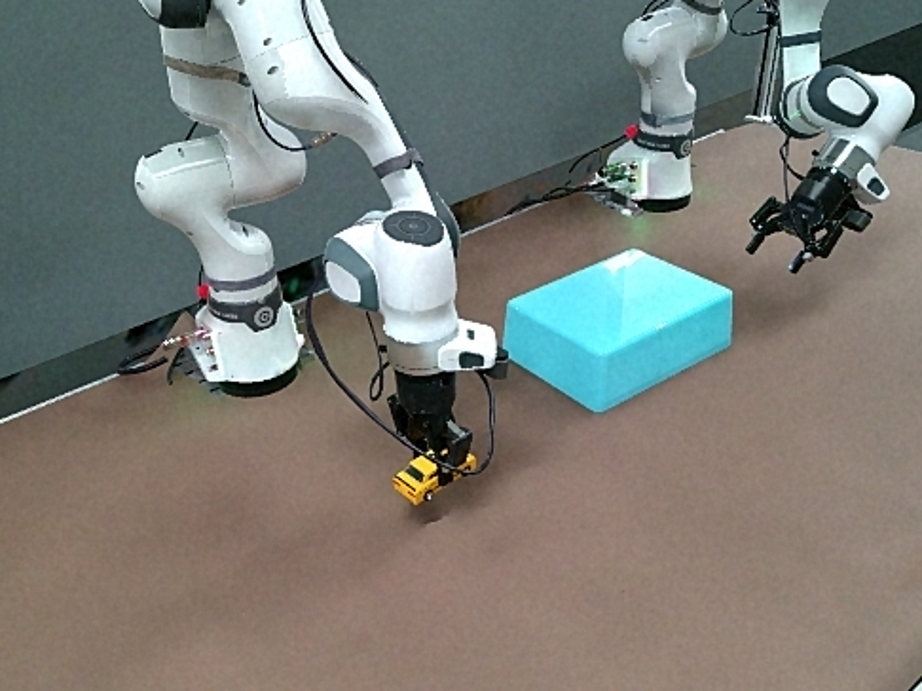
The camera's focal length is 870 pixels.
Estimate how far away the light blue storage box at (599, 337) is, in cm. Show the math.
Actual span ~ 34.8 cm
Opposite edges: (526, 368), (721, 286)
Span in pixels = sqrt((721 - 526)**2 + (368 - 286)**2) = 212 px
Depth = focal length * actual span / span in pixels = 870 * 34.8 / 212 = 142.8 cm
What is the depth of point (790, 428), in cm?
128.9
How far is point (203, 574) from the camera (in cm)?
113.0
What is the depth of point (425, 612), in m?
1.05
